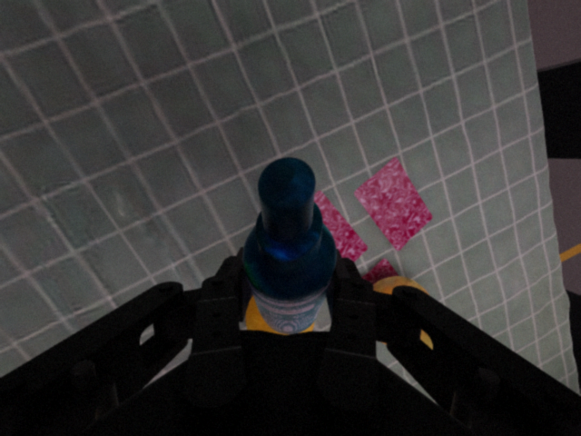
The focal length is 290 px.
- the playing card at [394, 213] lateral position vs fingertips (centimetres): right: 10.9
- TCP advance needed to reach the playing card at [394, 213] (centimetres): 15.9
